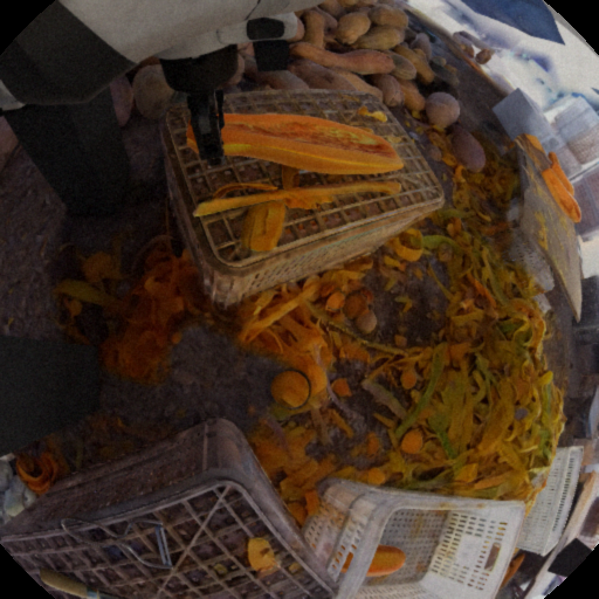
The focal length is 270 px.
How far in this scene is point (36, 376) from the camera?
0.744 ft

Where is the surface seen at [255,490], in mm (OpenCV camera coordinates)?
(-52, 228, 258)

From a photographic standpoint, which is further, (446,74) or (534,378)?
(446,74)

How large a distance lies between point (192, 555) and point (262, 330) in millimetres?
405

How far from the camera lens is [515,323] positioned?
70.6 centimetres

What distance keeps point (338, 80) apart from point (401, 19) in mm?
751

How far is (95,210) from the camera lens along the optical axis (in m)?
0.49

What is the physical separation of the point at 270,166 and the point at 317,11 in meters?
1.18

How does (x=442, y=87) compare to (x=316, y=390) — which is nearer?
(x=316, y=390)

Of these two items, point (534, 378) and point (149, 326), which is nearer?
point (149, 326)

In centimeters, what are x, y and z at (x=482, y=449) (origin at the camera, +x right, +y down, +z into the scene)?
(53.0, 43.5, 55.6)

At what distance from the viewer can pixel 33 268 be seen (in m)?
0.42

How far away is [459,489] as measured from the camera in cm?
57.6

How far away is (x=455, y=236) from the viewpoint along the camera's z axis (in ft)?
2.80

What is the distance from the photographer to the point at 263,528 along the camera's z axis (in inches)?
9.63

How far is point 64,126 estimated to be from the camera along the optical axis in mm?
236

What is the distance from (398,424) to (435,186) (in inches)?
23.87
